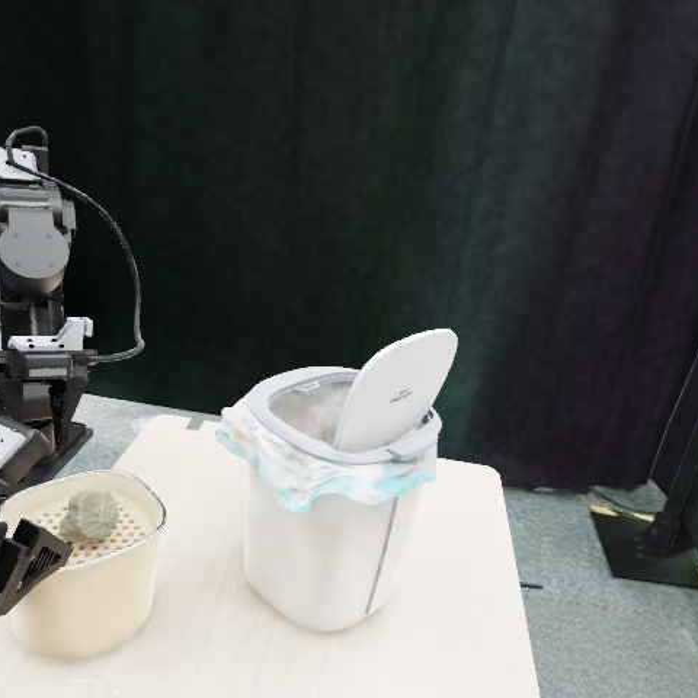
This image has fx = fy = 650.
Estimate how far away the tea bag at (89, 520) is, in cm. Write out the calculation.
Actual size ≈ 5.1 cm
Edge pixels: (89, 490), (89, 542)
Apparent size = 542 − 490 = 52 px
Depth = focal length × actual size / apparent size = 650 × 5.1 / 52 = 63.7 cm
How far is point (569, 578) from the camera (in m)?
1.888
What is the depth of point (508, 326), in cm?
200.6
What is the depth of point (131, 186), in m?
2.010
